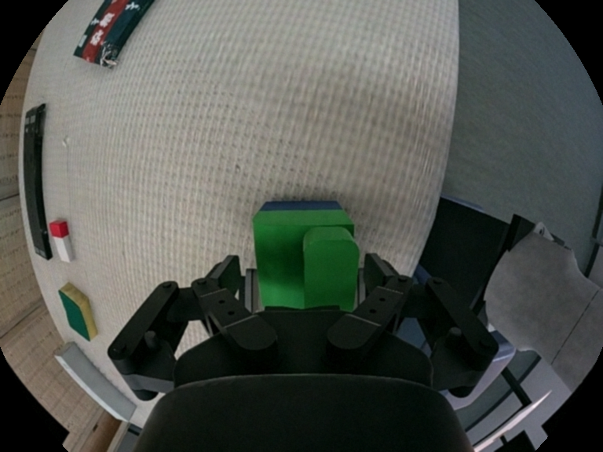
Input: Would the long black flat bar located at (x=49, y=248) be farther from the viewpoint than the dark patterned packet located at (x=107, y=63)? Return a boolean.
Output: True
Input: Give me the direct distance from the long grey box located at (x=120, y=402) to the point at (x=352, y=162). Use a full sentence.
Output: The distance of the long grey box located at (x=120, y=402) from the point at (x=352, y=162) is about 78 cm.
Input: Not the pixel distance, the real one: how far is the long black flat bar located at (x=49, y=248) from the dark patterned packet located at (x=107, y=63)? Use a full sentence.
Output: A string stretched from the long black flat bar located at (x=49, y=248) to the dark patterned packet located at (x=107, y=63) would measure 33 cm.
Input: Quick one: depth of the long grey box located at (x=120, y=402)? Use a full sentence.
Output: Looking through the camera, the long grey box located at (x=120, y=402) is about 33 cm away.
